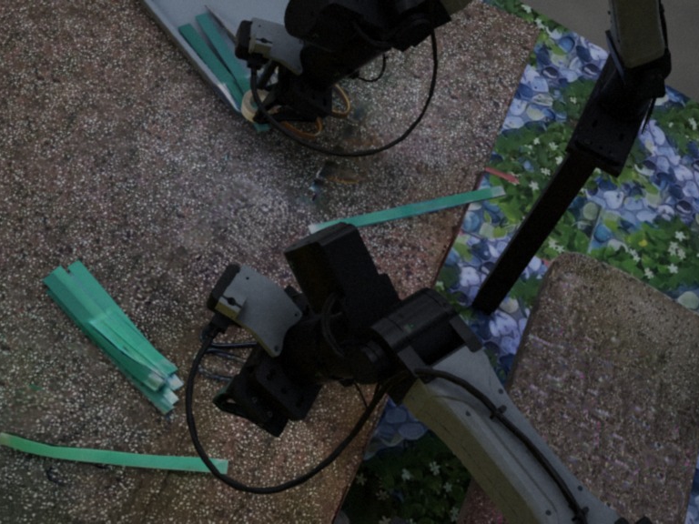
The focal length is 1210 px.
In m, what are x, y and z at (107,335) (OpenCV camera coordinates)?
(-0.273, 0.083, 1.356)

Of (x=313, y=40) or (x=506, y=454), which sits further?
(x=313, y=40)

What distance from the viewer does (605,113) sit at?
1663 mm

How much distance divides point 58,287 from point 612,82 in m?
0.78

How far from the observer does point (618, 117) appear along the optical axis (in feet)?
5.45

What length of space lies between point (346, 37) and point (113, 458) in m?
0.53

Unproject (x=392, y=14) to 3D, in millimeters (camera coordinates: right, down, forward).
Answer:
(48, -274, 1335)

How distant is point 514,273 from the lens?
6.698 ft

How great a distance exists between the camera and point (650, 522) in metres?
0.89

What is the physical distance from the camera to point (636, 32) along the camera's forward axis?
1491 millimetres

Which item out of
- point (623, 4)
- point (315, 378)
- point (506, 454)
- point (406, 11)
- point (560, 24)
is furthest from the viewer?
point (560, 24)

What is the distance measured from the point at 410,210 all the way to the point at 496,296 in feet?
2.00

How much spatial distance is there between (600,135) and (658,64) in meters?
0.13

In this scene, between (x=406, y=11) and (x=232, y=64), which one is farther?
(x=232, y=64)

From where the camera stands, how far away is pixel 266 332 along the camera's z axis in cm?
104.4

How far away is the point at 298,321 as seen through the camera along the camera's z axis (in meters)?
1.08

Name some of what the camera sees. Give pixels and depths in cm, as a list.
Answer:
- teal green strip (388, 213): 153.3 cm
- single green strip (136, 462): 129.4 cm
- green strips (116, 351): 135.0 cm
- black scissors (220, 353): 137.8 cm

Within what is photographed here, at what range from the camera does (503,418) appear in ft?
2.95
